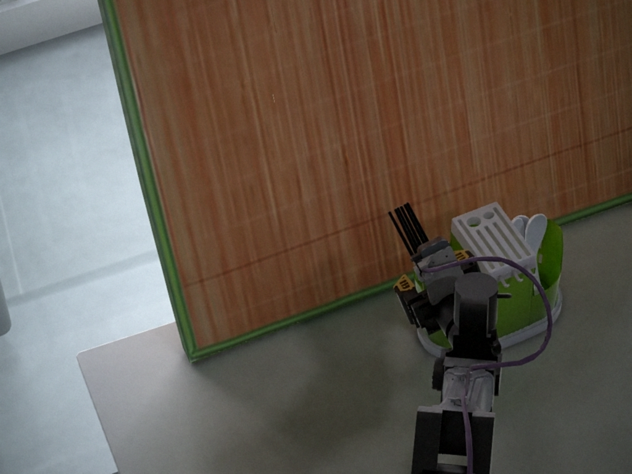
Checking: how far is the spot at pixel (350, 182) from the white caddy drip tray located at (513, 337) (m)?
0.33
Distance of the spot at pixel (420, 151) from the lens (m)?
2.66
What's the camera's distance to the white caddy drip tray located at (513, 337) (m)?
2.65
